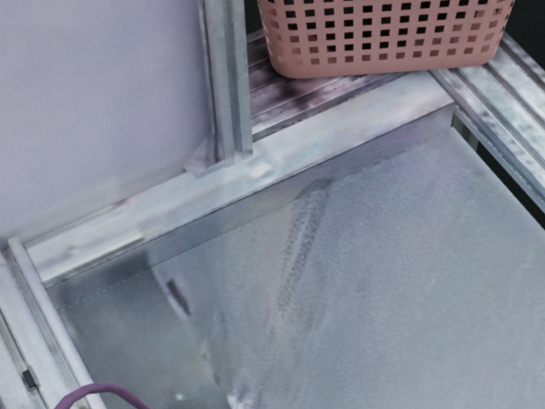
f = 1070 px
range delta the basket at pixel (459, 50) minus point (90, 379) (inches)	6
point (392, 122) distance from lens (inches)	40
dist the basket at pixel (459, 50) to point (145, 178) (inches)	13
distance between point (16, 7) and point (172, 161) (inches)	10
distance from camera to point (94, 88) (inches)	34
